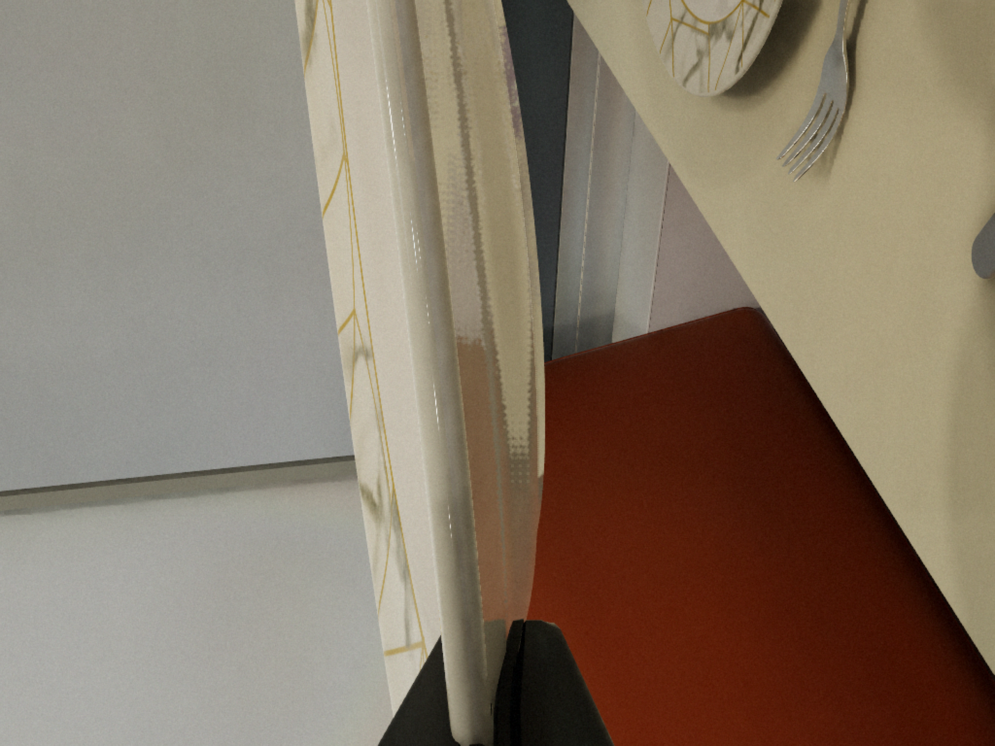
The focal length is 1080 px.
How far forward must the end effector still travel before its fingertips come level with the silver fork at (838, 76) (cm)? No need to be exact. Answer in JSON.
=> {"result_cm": 40}
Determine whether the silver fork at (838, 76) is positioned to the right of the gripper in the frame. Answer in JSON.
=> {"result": true}
